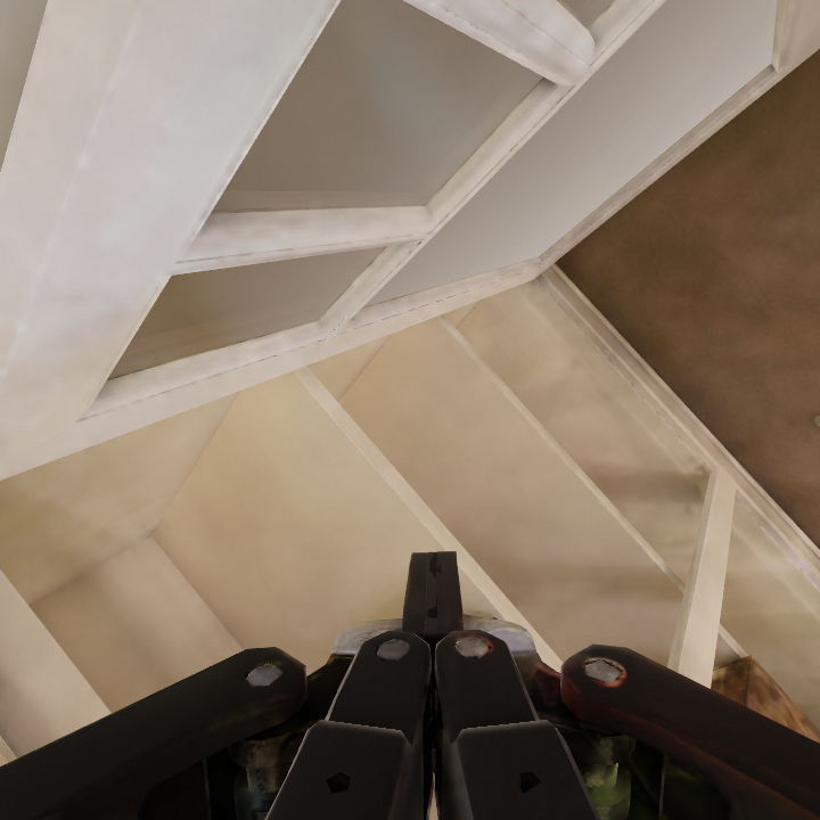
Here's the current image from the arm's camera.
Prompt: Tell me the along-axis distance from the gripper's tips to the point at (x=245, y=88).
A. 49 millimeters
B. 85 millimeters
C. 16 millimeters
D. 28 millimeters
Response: A

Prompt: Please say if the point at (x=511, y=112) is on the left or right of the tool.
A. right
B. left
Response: A

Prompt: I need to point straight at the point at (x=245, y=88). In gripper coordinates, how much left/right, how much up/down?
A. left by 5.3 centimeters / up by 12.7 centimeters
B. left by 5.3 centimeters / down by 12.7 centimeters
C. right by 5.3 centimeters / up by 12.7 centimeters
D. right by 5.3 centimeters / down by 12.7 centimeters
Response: A

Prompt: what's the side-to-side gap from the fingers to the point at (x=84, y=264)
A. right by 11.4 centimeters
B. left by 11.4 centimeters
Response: B

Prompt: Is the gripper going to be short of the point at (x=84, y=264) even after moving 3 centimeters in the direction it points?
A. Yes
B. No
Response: A

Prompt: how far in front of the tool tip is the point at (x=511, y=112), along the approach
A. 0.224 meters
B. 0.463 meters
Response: A

